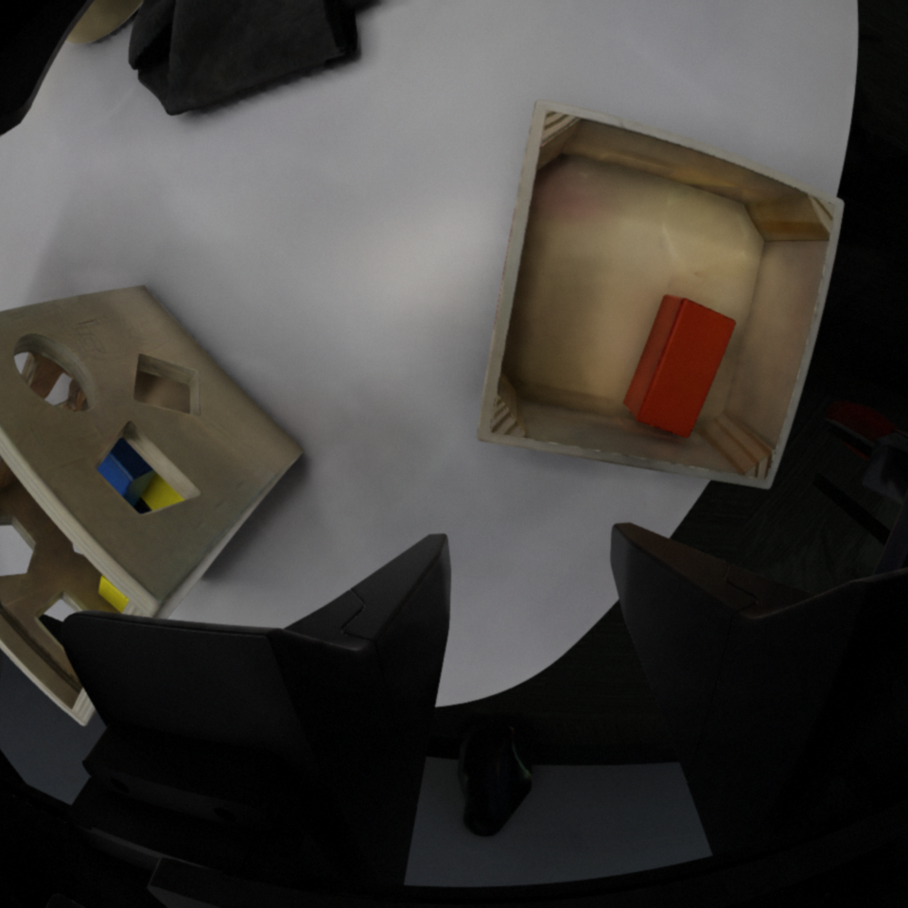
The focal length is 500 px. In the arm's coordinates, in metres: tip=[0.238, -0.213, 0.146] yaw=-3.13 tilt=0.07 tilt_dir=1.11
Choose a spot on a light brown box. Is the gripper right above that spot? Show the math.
Light brown box: at (716, 244)
Spot straight below the gripper: (519, 432)
Error right in the picture: about 0.103 m
Error up in the picture: about 0.074 m
Picture right, in the arm's axes = (cos(yaw), sin(yaw)) = (cos(-3.13), sin(-3.13)) = (-1.000, -0.012)
Picture up, in the arm's axes = (-sin(yaw), cos(yaw)) = (0.012, -1.000)
Move = error right * picture right + error up * picture up = 0.103 * (-1.000, -0.012) + 0.074 * (0.012, -1.000) = (-0.102, -0.075) m
Target = tip + move = (0.238, -0.213) + (-0.102, -0.075) = (0.136, -0.288) m
Distance to move = sqrt((-0.102)^2 + (-0.075)^2) = 0.127 m
Lined up (within 0.02 m)? 0.127 >= 0.02, so no
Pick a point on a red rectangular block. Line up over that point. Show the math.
Red rectangular block: at (669, 356)
Spot straight below the gripper: (519, 432)
Error right in the picture: about 0.068 m
Error up in the picture: about 0.022 m
Picture right, in the arm's axes = (cos(yaw), sin(yaw)) = (cos(-3.13), sin(-3.13)) = (-1.000, -0.012)
Picture up, in the arm's axes = (-sin(yaw), cos(yaw)) = (0.012, -1.000)
Move = error right * picture right + error up * picture up = 0.068 * (-1.000, -0.012) + 0.022 * (0.012, -1.000) = (-0.068, -0.023) m
Target = tip + move = (0.238, -0.213) + (-0.068, -0.023) = (0.170, -0.236) m
Distance to move = sqrt((-0.068)^2 + (-0.023)^2) = 0.072 m
Lined up to begin with (within 0.02 m)? 0.072 >= 0.02, so no
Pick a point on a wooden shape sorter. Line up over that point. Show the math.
Wooden shape sorter: at (55, 454)
Spot straight below the gripper: (519, 432)
Error right in the picture: about -0.156 m
Error up in the picture: about 0.024 m, after correcting for the viewing angle (in raw pixels, the point is below the landing spot)
Picture right, in the arm's axes = (cos(yaw), sin(yaw)) = (cos(-3.13), sin(-3.13)) = (-1.000, -0.012)
Picture up, in the arm's axes = (-sin(yaw), cos(yaw)) = (0.012, -1.000)
Move = error right * picture right + error up * picture up = -0.156 * (-1.000, -0.012) + 0.024 * (0.012, -1.000) = (0.156, -0.022) m
Target = tip + move = (0.238, -0.213) + (0.156, -0.022) = (0.394, -0.235) m
Distance to move = sqrt(0.156^2 + (-0.022)^2) = 0.158 m
Lined up to begin with (within 0.02 m)? 0.158 >= 0.02, so no
